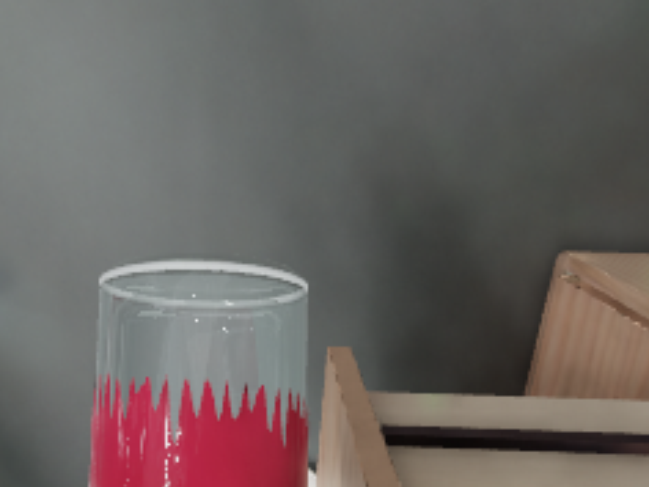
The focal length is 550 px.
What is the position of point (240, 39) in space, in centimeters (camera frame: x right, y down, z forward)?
(-7.0, -15.4, 43.1)

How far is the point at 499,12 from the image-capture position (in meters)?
0.462

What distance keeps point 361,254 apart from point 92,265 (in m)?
0.236

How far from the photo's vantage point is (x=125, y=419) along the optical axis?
105mm

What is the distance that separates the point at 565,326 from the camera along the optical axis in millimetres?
502

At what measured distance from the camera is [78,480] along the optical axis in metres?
0.508

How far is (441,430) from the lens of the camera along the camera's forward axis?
271 millimetres

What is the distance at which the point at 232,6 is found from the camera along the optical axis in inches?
16.67

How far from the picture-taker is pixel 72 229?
1.450 ft

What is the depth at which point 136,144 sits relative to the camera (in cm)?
43.5

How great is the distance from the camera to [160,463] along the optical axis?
101mm

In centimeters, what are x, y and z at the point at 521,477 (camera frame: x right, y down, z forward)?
(8.2, 10.4, 25.5)

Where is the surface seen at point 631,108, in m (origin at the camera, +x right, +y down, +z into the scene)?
(0.232, -0.103, 0.503)
